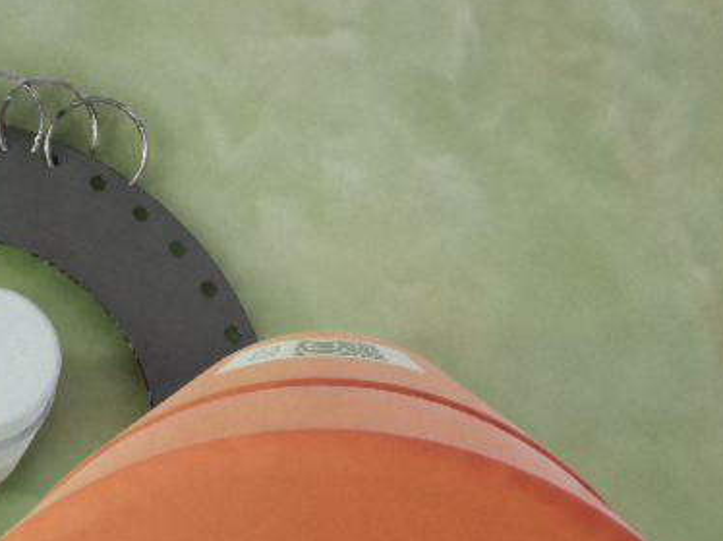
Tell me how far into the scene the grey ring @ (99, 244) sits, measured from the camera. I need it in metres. Roughly 0.316 metres.
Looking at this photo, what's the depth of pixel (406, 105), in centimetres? Roughly 36.5 centimetres.
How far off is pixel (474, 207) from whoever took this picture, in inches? Roughly 14.2 inches.
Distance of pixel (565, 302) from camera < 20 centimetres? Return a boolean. False
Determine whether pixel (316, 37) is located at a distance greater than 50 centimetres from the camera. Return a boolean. False
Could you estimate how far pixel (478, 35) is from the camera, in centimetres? Roughly 38.1 centimetres.
